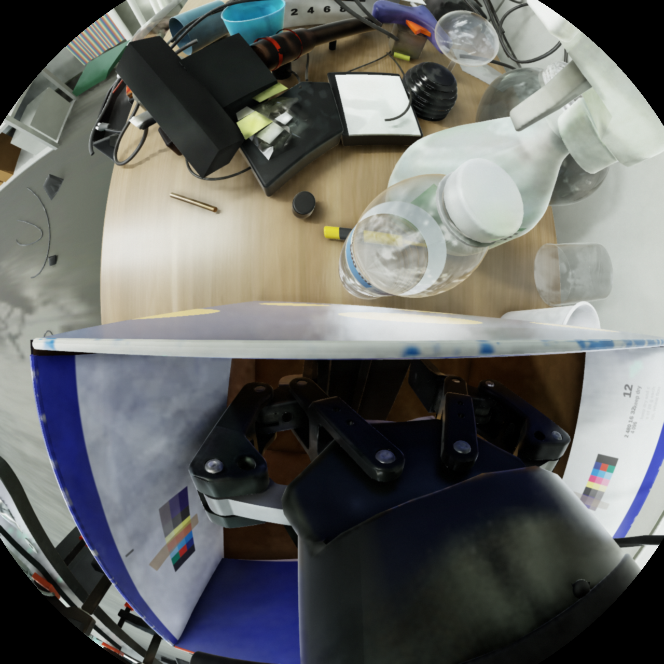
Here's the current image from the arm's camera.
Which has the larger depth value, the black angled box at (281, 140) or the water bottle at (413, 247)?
The black angled box is the more distant one.
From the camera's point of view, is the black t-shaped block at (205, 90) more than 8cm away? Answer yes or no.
Yes
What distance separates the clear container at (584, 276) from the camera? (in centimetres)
Looks like 19.5cm.
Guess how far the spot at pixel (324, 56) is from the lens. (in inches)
It's roughly 9.0in from the lens.
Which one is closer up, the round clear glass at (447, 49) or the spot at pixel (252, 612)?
I'd say the spot at pixel (252, 612).
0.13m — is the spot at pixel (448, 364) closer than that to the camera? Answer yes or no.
No
